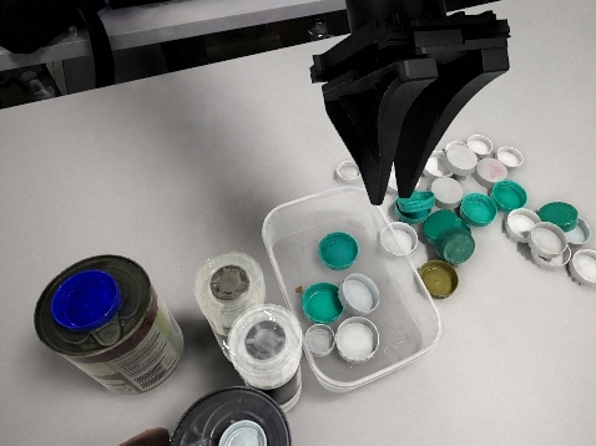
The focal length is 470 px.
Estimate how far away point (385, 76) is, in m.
0.240
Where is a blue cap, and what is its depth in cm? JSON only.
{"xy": [77, 310], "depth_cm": 32.3}
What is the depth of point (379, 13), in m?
0.251
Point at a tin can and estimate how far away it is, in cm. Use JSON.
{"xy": [119, 363], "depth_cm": 33.3}
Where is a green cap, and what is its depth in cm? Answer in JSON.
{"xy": [428, 202], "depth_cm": 49.5}
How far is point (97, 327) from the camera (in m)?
0.315
